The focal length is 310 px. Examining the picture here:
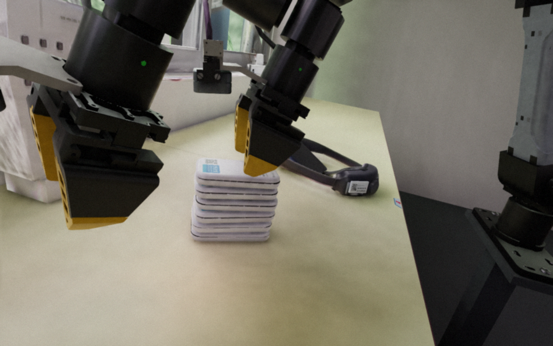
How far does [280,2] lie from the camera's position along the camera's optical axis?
311mm

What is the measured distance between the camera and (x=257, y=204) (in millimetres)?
384

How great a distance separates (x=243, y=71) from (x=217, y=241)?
210mm

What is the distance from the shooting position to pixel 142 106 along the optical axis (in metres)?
0.21

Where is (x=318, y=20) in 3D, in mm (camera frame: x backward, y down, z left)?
(-320, -159, -44)

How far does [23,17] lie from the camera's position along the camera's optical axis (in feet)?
1.08

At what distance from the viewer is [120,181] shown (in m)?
0.20

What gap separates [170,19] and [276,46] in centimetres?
17.3

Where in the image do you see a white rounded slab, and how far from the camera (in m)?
[233,214], 0.380 m

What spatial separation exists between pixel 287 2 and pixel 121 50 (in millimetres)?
200

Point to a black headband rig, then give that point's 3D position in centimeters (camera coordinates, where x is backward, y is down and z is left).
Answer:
(353, 180), at (-58.7, 1.4, -14.7)

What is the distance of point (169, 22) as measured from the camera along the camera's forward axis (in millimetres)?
193

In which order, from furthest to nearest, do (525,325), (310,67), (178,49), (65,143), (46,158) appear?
(525,325) → (178,49) → (310,67) → (46,158) → (65,143)

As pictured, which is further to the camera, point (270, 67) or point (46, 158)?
point (270, 67)

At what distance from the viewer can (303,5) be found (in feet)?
1.06

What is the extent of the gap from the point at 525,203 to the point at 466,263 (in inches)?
65.77

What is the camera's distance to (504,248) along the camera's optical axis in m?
0.45

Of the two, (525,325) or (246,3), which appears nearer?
(246,3)

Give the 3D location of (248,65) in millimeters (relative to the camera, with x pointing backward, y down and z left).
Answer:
(-1422, -497, 132)
